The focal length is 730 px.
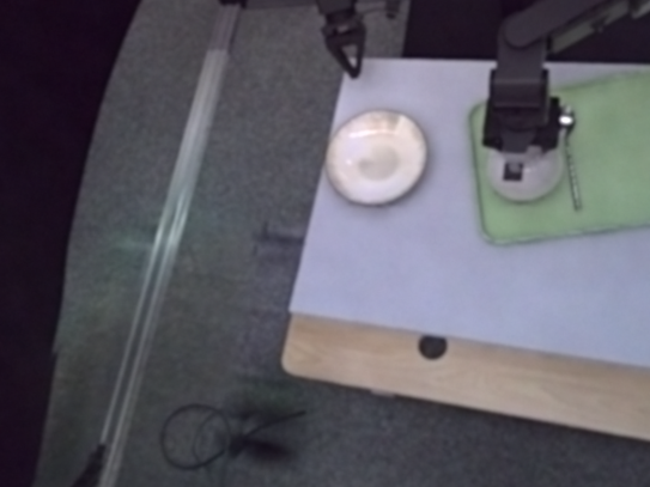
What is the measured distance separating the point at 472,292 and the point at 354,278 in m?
0.198

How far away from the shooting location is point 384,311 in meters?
1.207

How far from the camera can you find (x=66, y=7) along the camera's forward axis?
2.198 metres

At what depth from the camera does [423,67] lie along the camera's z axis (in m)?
1.346

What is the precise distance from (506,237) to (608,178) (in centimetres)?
18.2

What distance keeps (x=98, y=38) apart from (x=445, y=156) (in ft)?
4.973

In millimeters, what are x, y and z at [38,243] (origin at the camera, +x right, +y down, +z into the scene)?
(-835, 1, 2091)

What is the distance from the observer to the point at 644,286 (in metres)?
1.109

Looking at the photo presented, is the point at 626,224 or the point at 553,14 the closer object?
the point at 553,14

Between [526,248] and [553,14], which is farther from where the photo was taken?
[526,248]

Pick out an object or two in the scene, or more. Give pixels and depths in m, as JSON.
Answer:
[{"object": "beige plate", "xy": [392, 152], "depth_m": 1.296}]

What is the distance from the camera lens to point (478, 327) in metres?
1.156

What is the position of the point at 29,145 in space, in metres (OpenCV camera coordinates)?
(-0.848, -0.280, 2.067)

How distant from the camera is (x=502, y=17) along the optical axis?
5.831 ft

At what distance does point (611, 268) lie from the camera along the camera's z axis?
1131mm

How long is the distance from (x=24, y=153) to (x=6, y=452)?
830 mm

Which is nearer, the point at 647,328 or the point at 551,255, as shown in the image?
the point at 647,328

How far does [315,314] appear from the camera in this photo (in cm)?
123.7
